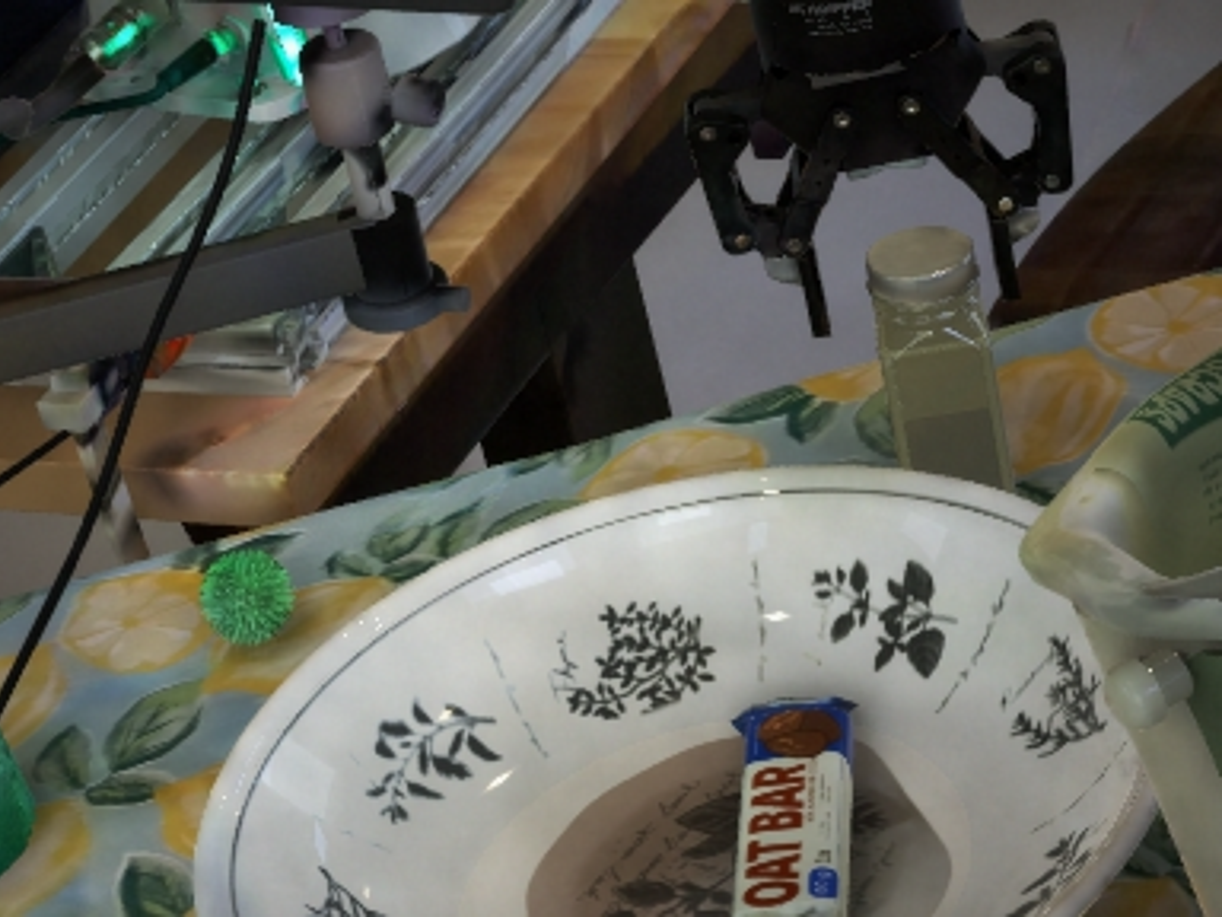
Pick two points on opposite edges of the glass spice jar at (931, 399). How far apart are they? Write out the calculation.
Actual size ≈ 4.2 cm
Endpoints: (888, 407), (998, 388)
Size in pixels = √((998 - 888)² + (407 - 388)²) = 112 px
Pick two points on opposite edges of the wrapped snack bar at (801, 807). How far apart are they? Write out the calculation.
Actual size ≈ 3.7 cm
Endpoints: (742, 807), (852, 807)
Size in pixels = 852 - 742 = 110 px
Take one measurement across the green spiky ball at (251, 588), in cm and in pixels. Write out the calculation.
Actual size ≈ 3.7 cm
Endpoints: (222, 633), (272, 557)
Size in pixels = √((272 - 222)² + (633 - 557)²) = 91 px
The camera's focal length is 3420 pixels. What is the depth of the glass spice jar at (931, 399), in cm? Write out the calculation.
Distance from the camera = focal length × actual size / size in pixels = 3420 × 4.2 / 112 = 128.2 cm
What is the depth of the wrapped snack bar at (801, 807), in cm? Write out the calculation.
Distance from the camera = focal length × actual size / size in pixels = 3420 × 3.7 / 110 = 115.0 cm
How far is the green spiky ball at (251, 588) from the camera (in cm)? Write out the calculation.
Distance from the camera = focal length × actual size / size in pixels = 3420 × 3.7 / 91 = 139.1 cm
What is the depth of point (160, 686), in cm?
137.8
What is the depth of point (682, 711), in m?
1.254
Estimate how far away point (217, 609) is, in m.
1.370
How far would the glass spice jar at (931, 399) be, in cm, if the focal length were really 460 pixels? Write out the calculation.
Distance from the camera = focal length × actual size / size in pixels = 460 × 4.2 / 112 = 17.2 cm
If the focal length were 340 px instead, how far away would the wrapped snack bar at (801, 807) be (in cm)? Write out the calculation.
Distance from the camera = focal length × actual size / size in pixels = 340 × 3.7 / 110 = 11.4 cm
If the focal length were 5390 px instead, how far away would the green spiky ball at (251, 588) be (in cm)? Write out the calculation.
Distance from the camera = focal length × actual size / size in pixels = 5390 × 3.7 / 91 = 219.2 cm
